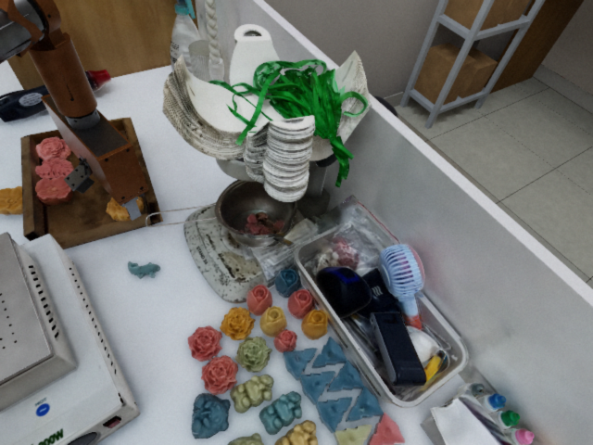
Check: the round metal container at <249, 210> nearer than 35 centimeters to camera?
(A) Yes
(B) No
B
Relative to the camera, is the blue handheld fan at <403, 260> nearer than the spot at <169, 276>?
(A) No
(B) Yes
B
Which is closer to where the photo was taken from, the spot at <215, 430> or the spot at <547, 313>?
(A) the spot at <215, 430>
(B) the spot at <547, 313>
B
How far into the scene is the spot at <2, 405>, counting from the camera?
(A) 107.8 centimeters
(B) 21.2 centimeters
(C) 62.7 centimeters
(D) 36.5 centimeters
D
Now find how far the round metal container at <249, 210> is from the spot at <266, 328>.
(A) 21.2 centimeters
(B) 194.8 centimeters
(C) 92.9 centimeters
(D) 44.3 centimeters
A
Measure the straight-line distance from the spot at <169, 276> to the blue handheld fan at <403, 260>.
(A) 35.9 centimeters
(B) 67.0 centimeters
A
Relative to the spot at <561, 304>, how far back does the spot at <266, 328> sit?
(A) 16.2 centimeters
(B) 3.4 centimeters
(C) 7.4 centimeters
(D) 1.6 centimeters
A
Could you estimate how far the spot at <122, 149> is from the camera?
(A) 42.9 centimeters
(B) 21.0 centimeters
A
